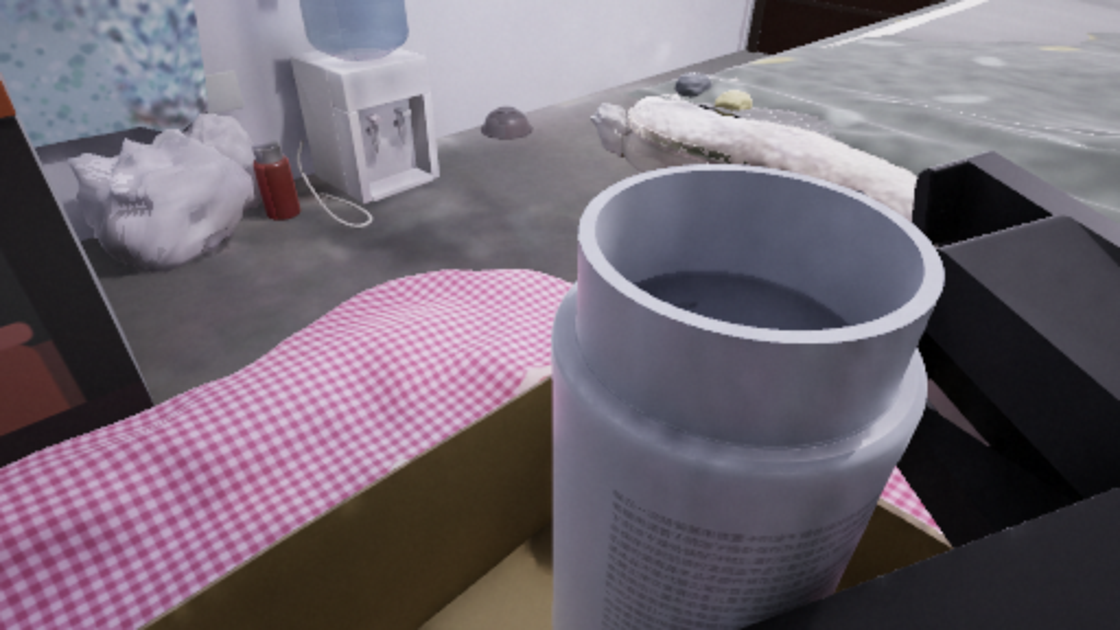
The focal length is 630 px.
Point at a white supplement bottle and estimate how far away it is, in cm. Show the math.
Pixel: (694, 480)
Edge pixels: (553, 397), (926, 397)
Size in the image = 926 − 553 = 373 px
Real size ≈ 4.6 cm
Distance = focal length × real size ÷ size in the image = 630 × 4.6 ÷ 373 = 7.8 cm
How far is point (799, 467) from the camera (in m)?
0.069
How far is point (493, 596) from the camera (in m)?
0.318
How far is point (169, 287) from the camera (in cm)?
129.5
